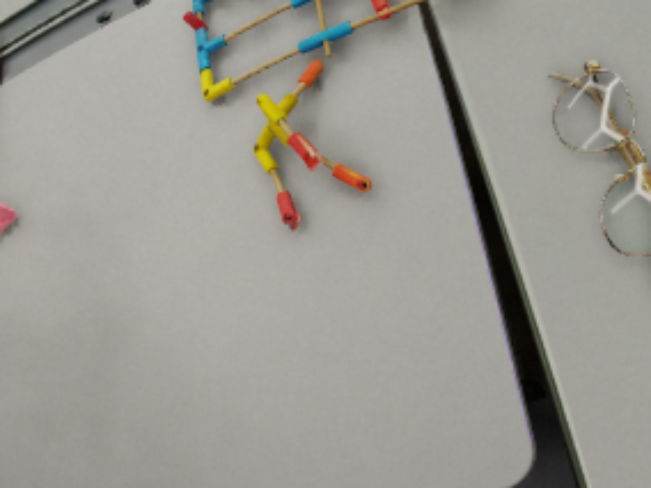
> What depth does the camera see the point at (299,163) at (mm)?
~452 mm
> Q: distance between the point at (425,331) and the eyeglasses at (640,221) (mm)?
~142 mm
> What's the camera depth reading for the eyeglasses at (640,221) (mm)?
~343 mm
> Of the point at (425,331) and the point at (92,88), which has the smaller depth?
the point at (425,331)
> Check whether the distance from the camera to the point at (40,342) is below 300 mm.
no
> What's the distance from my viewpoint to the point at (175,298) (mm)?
~462 mm
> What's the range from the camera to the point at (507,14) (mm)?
~424 mm
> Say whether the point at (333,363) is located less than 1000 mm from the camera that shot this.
yes
